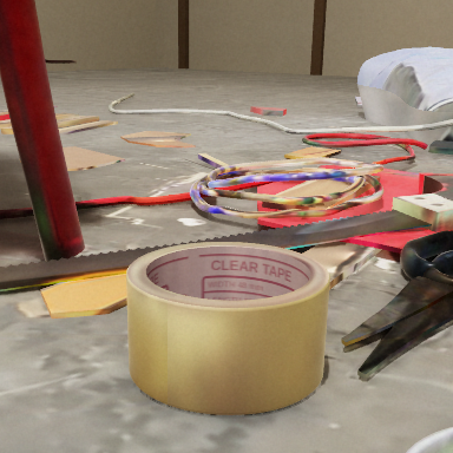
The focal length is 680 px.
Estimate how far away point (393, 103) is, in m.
1.27
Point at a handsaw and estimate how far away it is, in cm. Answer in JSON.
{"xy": [439, 211], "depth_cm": 55.3}
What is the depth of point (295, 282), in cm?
35.2
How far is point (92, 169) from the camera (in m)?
0.85
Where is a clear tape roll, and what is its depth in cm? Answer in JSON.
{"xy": [223, 355], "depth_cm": 29.0}
